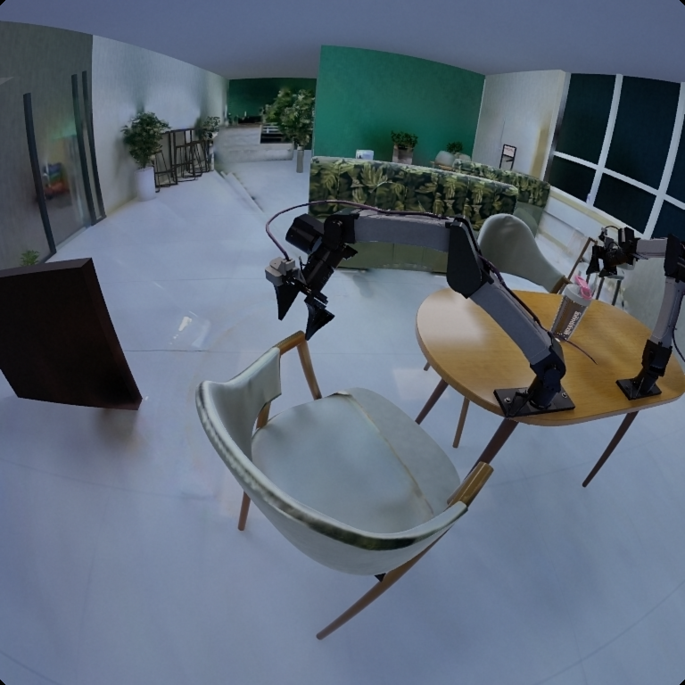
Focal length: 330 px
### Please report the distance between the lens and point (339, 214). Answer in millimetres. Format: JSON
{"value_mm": 586}

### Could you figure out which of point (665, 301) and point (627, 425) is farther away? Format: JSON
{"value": "point (627, 425)"}

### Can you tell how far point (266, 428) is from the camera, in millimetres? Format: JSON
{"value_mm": 766}

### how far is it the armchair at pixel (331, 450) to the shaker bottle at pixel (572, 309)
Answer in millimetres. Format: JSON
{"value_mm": 759}

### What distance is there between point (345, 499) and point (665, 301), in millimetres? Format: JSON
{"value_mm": 1008}

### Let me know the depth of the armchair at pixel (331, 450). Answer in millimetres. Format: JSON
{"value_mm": 734}

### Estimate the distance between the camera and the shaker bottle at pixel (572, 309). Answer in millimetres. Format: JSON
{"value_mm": 779}

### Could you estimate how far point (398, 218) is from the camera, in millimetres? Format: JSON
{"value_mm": 559}

